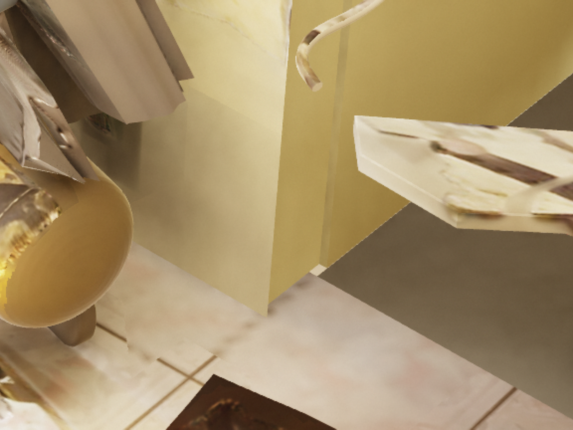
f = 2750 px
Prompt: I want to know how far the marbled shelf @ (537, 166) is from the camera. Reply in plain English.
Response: I'd estimate 3.03 m.

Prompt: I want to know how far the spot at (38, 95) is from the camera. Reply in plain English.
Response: I'd estimate 2.92 m.

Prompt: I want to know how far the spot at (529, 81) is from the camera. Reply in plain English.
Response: I'd estimate 3.62 m.

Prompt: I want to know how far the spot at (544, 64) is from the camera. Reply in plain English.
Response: I'd estimate 3.64 m.

